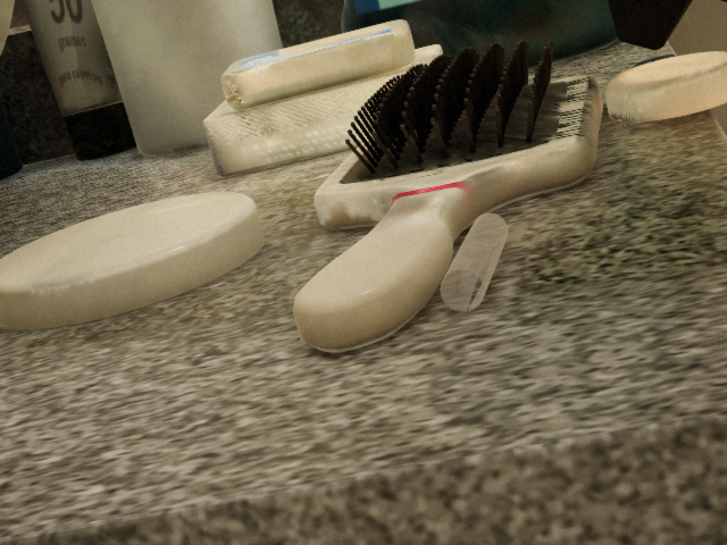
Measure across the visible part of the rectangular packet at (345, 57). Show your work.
Actual span ≈ 7.7 cm
Edges: (222, 88), (413, 41)
Span in the image = √((413 − 222)² + (88 − 41)²) = 197 px
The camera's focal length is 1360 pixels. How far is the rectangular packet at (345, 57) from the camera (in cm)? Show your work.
Distance = focal length × actual span / span in the image = 1360 × 7.7 / 197 = 53.2 cm
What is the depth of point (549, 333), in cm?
27.9
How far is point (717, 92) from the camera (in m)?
0.44
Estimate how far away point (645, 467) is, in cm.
22.6
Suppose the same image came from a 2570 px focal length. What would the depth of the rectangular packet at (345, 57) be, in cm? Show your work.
Distance = focal length × actual span / span in the image = 2570 × 7.7 / 197 = 100.5 cm
